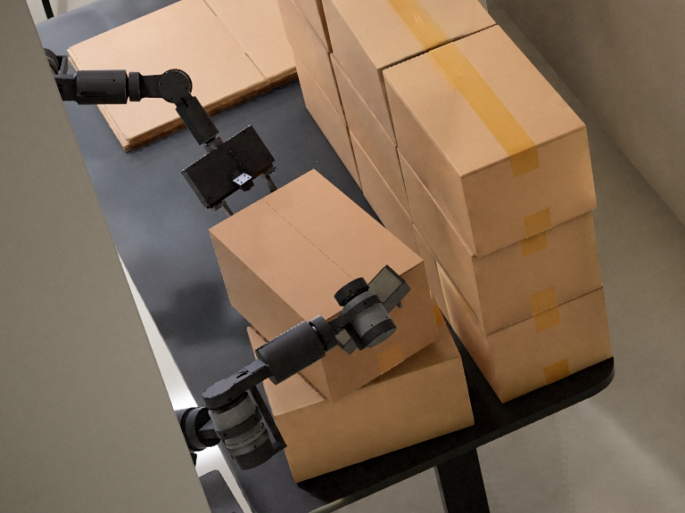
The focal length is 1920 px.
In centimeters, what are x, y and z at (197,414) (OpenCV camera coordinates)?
(-23.2, 25.4, 307.6)

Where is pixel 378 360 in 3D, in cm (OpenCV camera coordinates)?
(6.5, 18.8, 347.6)

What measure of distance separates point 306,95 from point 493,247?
1128mm

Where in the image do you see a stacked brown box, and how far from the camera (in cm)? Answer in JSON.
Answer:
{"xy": [497, 156], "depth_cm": 330.8}

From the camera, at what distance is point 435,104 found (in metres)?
3.445

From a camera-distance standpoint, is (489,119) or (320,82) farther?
(320,82)

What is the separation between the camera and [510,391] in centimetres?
367.2

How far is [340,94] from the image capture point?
4029 millimetres

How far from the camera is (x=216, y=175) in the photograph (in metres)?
3.627

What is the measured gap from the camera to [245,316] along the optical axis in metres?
3.662

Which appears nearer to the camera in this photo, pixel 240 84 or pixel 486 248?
pixel 486 248

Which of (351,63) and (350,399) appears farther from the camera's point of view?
(351,63)

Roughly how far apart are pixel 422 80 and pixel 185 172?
0.482 meters

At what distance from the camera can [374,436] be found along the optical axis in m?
3.608

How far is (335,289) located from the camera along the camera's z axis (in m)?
3.395

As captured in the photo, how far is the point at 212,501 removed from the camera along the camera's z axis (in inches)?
167.50

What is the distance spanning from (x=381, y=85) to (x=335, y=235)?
0.998 ft

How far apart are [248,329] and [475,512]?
720 mm
